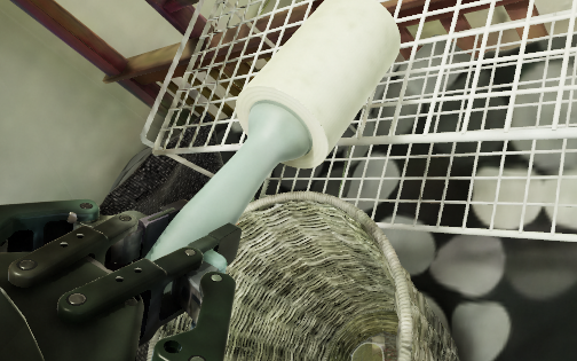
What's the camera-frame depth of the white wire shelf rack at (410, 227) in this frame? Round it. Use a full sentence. Relative to the camera, the white wire shelf rack at (410, 227) sits at a depth of 57 centimetres.
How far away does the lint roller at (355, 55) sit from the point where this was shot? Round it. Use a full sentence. Relative to the camera, the lint roller at (355, 55) sits at a depth of 31 centimetres.
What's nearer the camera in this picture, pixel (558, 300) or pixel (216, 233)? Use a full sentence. Between pixel (558, 300) and pixel (216, 233), the one more in the foreground is pixel (216, 233).
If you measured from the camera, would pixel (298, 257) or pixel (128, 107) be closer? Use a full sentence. Weighing pixel (298, 257) against pixel (128, 107) for camera distance, the nearer is pixel (298, 257).
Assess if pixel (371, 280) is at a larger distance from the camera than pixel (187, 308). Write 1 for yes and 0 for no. 1
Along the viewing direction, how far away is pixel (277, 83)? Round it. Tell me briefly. Pixel (277, 83) appears at a camera distance of 29 centimetres.
